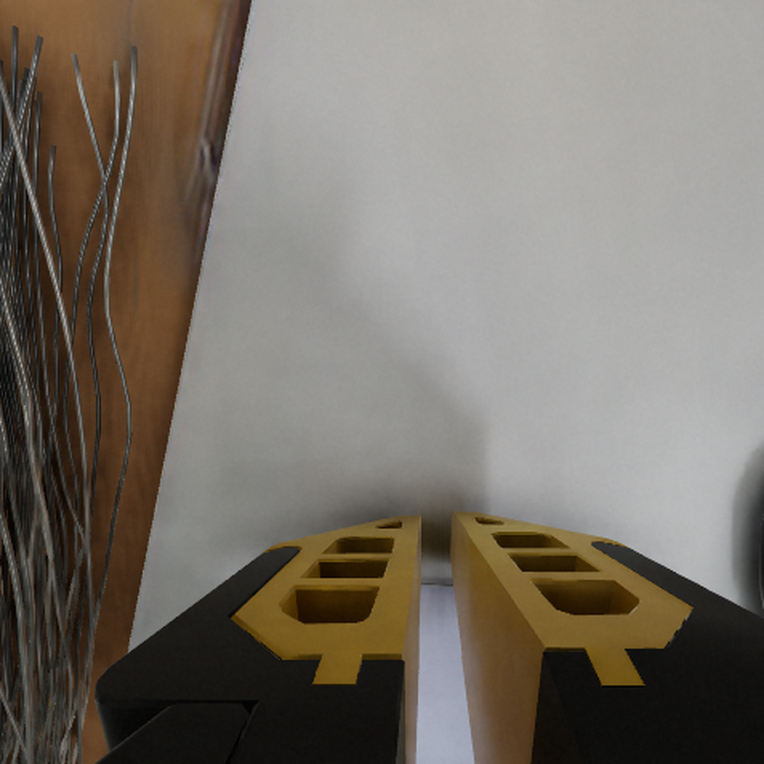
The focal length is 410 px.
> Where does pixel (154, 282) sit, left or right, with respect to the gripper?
left
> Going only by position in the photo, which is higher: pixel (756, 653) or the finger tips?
the finger tips
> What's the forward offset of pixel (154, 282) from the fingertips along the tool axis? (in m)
around 0.008m
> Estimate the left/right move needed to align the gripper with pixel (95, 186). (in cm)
7.4cm left
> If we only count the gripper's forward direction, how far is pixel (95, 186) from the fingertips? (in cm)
around 0.9cm
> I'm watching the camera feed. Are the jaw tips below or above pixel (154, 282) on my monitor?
below
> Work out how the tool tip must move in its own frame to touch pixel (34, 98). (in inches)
3.2in left, then 3.8in up, then 0.3in forward
